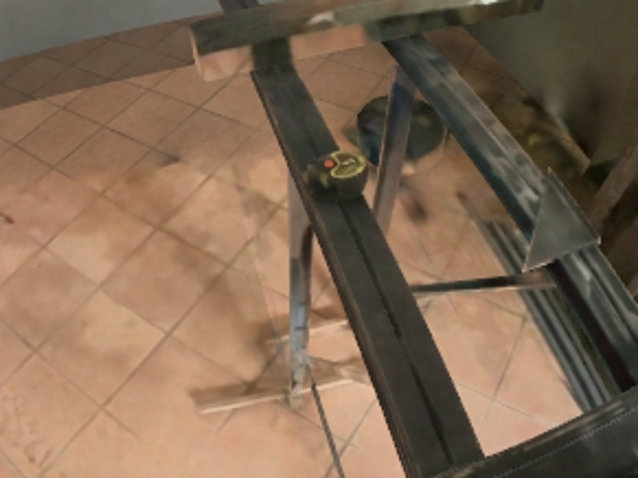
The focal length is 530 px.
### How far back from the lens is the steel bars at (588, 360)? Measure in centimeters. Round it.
149 cm

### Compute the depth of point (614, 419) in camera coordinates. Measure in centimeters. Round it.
40 cm

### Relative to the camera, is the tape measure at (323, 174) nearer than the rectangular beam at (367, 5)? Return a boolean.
true

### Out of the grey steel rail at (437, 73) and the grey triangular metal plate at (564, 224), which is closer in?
the grey triangular metal plate

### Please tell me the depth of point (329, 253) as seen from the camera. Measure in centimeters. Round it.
59 cm

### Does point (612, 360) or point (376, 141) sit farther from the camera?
point (376, 141)

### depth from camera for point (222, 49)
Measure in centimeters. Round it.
75 cm

